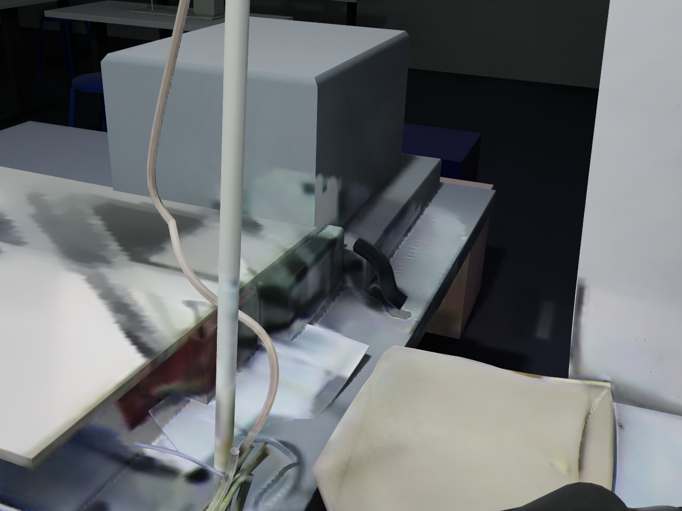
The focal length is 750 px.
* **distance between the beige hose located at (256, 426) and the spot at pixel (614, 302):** 510 millimeters
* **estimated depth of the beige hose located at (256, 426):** 766 millimeters
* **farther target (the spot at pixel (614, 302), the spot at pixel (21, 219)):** the spot at pixel (21, 219)
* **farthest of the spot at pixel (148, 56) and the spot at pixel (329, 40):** the spot at pixel (329, 40)
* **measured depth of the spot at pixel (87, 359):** 874 millimeters
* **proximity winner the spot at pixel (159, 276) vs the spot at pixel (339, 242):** the spot at pixel (159, 276)
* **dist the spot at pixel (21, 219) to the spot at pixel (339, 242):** 518 millimeters
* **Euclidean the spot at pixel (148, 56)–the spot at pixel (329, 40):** 369 millimeters
